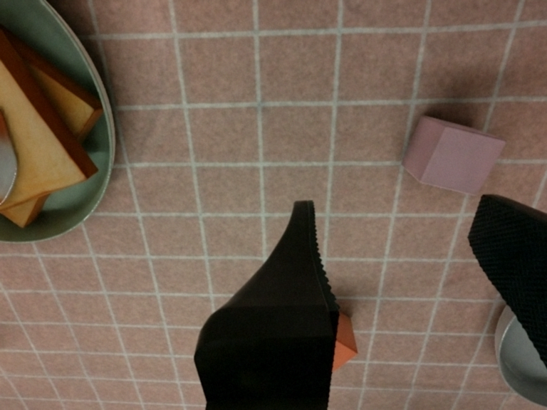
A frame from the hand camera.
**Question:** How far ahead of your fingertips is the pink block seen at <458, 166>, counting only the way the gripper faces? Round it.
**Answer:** Around 6 cm

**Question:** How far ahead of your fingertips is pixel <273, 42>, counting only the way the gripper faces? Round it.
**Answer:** Around 10 cm

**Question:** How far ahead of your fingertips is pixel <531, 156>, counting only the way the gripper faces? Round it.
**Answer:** Around 9 cm

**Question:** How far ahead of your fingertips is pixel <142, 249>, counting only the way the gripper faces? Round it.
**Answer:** Around 9 cm

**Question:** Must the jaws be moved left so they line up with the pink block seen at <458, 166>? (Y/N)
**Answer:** N

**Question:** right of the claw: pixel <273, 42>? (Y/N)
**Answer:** N

